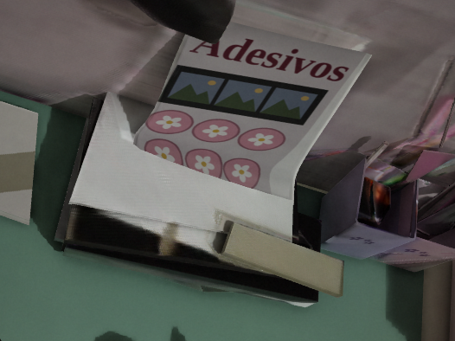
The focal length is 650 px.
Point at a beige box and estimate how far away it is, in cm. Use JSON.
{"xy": [297, 269], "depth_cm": 62.9}
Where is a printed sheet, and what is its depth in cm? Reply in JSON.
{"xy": [242, 93], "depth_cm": 58.4}
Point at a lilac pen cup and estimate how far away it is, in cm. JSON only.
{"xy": [346, 238], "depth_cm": 67.3}
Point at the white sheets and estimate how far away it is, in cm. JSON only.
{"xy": [196, 205], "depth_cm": 64.6}
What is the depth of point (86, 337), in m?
0.644
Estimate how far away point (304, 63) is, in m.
0.546
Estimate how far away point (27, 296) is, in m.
0.648
